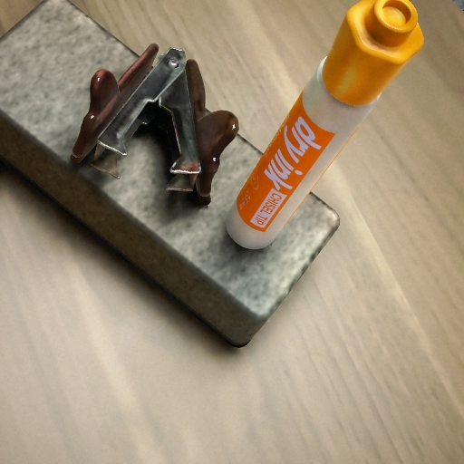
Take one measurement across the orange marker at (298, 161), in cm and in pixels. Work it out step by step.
Real span ≈ 1.7 cm
Edge pixels: (270, 142), (321, 176)
Span in the image = √((321 − 270)² + (176 − 142)²) = 61 px
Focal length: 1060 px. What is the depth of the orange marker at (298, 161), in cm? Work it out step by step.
Distance = focal length × real span / span in the image = 1060 × 1.7 / 61 = 29.5 cm
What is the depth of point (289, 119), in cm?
28.4
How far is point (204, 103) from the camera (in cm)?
34.1
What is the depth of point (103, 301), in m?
0.351
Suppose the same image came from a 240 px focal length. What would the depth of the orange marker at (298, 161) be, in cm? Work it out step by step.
Distance = focal length × real span / span in the image = 240 × 1.7 / 61 = 6.7 cm
